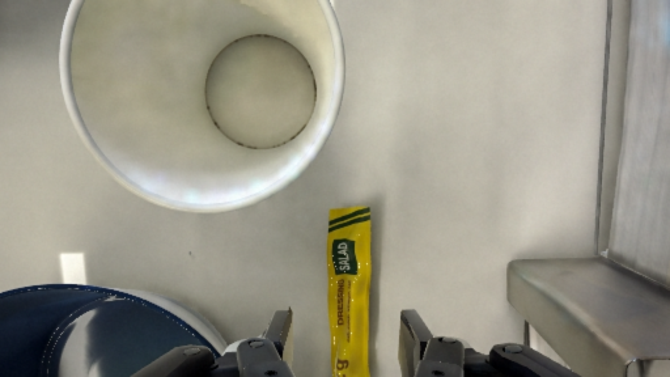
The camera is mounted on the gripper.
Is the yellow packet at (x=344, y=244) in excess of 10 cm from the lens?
yes
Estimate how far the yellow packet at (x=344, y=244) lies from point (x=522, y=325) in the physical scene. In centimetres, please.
11.5 cm or so.
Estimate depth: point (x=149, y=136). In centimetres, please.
I'd say 18.1 cm.
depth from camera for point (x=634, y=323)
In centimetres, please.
Looks like 18.1 cm.
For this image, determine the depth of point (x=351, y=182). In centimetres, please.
That's 26.3 cm.
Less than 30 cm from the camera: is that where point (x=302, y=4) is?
yes
